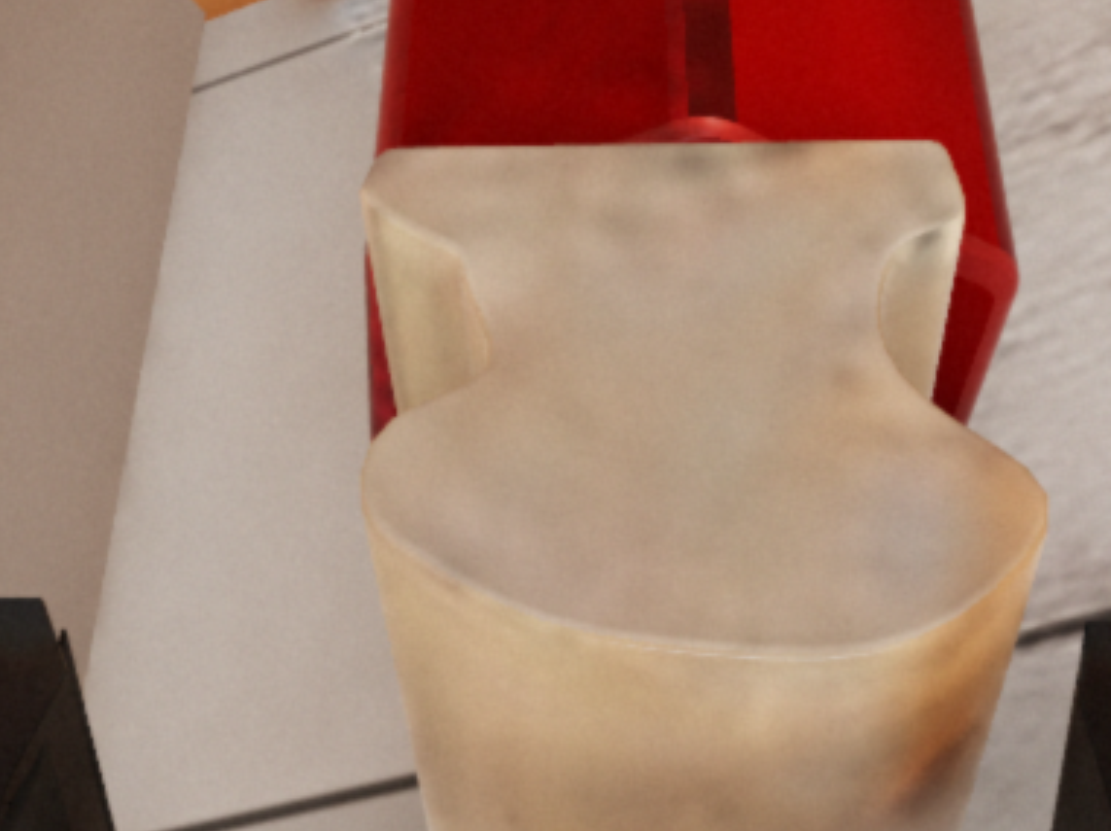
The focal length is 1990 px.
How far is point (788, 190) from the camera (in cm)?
10.1
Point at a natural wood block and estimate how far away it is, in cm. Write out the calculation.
Pixel: (759, 689)
Edge pixels: (376, 574), (1035, 574)
Apparent size = 1035 - 376 = 659 px
Physical size: about 2.9 cm
Distance from the camera = focal length * physical size / apparent size = 1990 * 2.9 / 659 = 8.8 cm
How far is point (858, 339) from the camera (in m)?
0.095
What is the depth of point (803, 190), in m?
0.101
